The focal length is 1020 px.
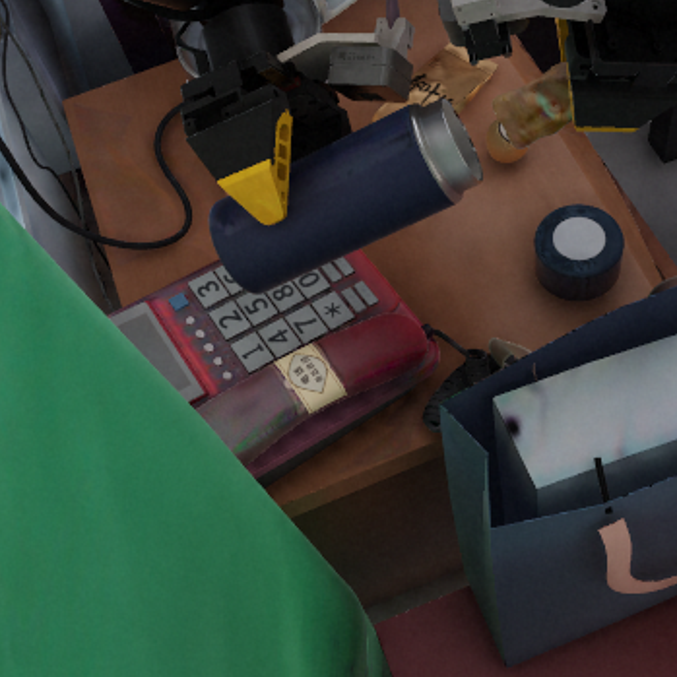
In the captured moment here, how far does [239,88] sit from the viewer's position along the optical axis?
59.9 cm

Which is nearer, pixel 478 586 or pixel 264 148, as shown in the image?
pixel 264 148

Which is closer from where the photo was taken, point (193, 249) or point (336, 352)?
point (336, 352)

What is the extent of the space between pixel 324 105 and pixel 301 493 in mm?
264

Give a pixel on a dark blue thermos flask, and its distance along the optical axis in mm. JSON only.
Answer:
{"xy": [429, 161], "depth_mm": 577}

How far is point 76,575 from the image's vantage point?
360 mm

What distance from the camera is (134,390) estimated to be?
45.2 centimetres

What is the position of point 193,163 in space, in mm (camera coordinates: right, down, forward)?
(-124, -149, 870)

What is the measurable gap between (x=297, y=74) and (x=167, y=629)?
0.357m

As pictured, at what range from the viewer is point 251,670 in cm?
52.8

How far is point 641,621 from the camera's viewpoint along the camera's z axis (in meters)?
0.796

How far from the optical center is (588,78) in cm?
50.8

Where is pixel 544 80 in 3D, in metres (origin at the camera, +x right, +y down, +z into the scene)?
(0.117, -0.147, 0.572)

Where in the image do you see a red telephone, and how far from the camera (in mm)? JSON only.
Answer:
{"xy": [266, 402], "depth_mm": 660}

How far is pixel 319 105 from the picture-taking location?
2.141ft

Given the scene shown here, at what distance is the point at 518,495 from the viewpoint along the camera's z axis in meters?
0.640

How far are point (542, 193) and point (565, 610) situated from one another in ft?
1.036

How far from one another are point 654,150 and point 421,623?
30.67 inches

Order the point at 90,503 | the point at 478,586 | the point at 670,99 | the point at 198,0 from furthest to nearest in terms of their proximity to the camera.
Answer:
the point at 478,586 → the point at 198,0 → the point at 670,99 → the point at 90,503
